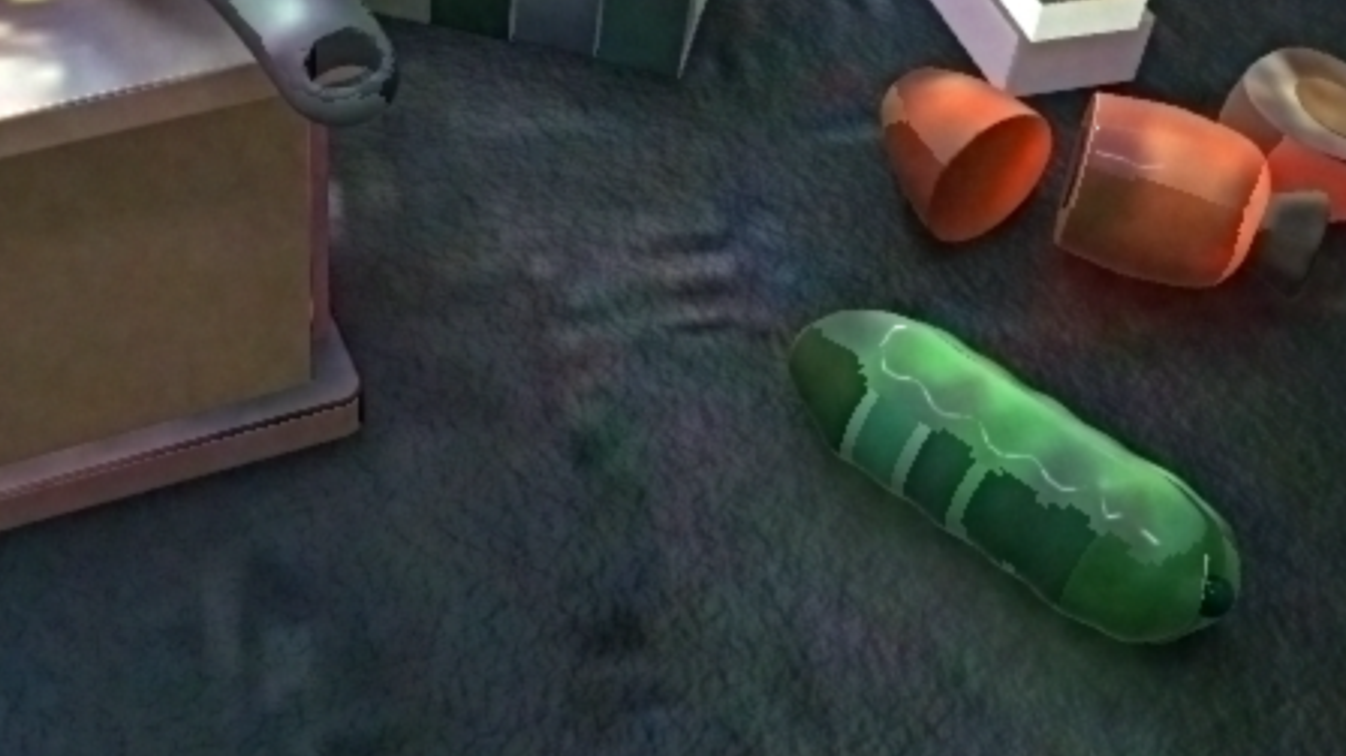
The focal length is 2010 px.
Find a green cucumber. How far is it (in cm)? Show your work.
Position in the image: (983, 444)
Endpoints: (795, 341), (1228, 612)
Span in pixels = sqrt((1228 - 795)^2 + (612 - 341)^2) = 511 px
Physical span ≈ 9.4 cm
Depth = focal length * physical span / span in pixels = 2010 * 9.4 / 511 = 37.0 cm
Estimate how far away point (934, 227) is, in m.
0.449
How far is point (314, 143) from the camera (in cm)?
38.2
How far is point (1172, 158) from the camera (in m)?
0.427
